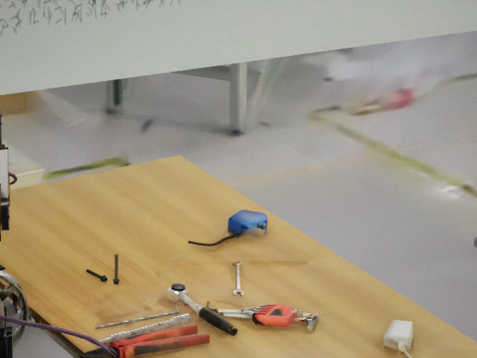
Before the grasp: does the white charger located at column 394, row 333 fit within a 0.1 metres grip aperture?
yes
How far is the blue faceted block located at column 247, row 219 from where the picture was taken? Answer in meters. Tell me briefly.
Depth: 3.45 metres.
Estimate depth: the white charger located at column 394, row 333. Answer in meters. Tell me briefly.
About 3.04 metres from the camera.
